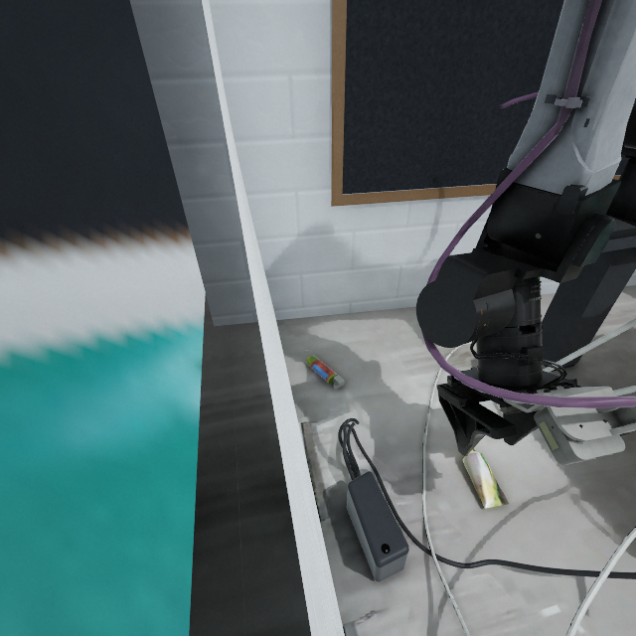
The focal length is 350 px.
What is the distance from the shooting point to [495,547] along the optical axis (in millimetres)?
371

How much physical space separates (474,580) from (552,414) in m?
0.21

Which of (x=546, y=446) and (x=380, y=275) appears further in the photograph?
(x=380, y=275)

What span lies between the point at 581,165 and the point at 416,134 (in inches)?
13.32

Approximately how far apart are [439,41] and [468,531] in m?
0.61

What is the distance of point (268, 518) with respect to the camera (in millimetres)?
397

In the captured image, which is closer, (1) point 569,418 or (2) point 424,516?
(1) point 569,418

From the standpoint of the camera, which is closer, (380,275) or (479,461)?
(479,461)

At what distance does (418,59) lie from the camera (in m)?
0.47

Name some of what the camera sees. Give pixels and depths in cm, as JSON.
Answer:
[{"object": "dark grey rectangular box", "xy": [366, 508], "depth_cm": 35.0}, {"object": "small squeeze tube", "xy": [479, 480], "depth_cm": 41.5}, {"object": "white cable", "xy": [596, 586], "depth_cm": 24.0}]

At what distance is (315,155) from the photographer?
52.6 cm

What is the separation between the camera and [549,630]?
1.039ft

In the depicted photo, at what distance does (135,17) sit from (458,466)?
2.187 ft

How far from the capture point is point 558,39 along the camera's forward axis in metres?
0.22

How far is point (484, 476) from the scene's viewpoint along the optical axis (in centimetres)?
41.7

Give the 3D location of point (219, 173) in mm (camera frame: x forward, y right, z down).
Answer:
(521, -147, -216)

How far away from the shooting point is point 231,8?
41.3cm

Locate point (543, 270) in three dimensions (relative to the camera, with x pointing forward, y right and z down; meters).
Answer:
(0.288, 0.186, -0.039)
